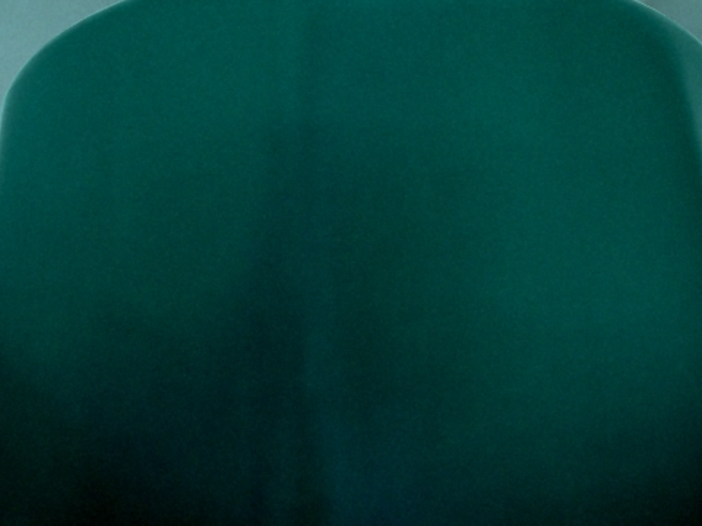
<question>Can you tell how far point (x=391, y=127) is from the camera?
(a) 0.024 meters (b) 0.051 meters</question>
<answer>(b)</answer>
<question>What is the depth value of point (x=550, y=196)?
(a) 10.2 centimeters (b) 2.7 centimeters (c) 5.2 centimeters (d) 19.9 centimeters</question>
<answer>(c)</answer>
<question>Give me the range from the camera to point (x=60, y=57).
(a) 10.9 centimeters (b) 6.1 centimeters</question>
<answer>(b)</answer>
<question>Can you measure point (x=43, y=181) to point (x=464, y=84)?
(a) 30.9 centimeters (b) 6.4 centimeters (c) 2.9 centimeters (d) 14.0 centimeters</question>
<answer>(c)</answer>
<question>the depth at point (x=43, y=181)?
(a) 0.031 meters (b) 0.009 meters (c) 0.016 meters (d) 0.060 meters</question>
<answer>(d)</answer>
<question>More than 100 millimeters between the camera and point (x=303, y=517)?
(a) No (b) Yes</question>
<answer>(a)</answer>
